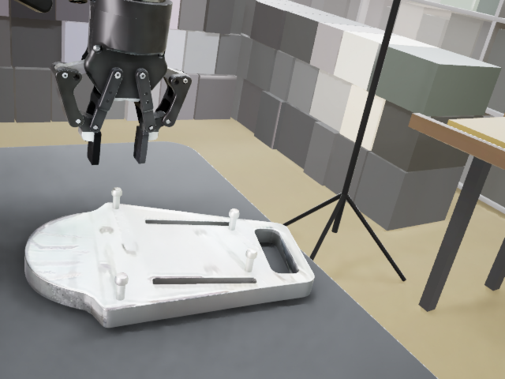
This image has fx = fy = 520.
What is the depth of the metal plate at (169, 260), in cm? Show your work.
True size ≈ 28.3 cm
Edge pixels: (24, 271), (288, 229)
Apparent size = sqrt((288 - 24)^2 + (271 - 229)^2) = 267 px
Depth = focal length * true size / apparent size = 520 * 28.3 / 267 = 55.1 cm
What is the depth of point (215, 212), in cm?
65.8
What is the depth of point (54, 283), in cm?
44.9
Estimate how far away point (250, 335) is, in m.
0.46
